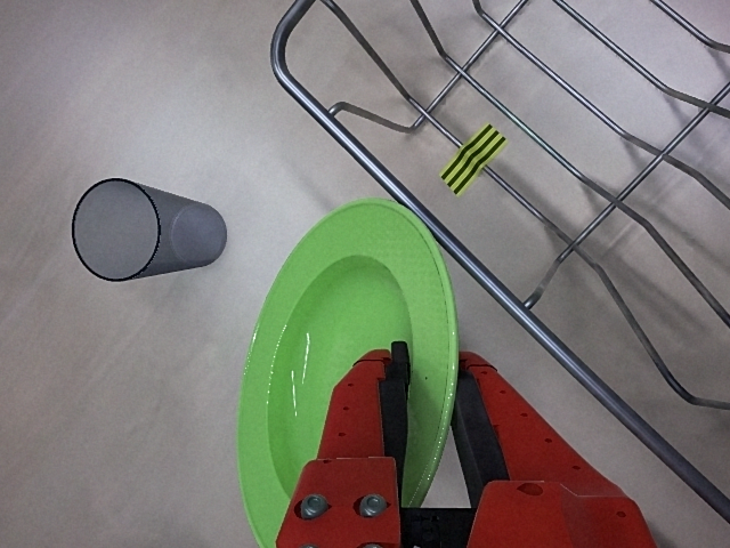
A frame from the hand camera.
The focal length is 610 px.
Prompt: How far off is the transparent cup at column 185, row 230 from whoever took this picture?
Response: 28.4cm.

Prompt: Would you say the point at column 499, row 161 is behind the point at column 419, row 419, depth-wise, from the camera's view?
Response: Yes.

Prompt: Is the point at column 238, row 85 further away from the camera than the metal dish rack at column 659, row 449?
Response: Yes.

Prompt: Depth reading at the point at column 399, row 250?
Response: 19.0cm.

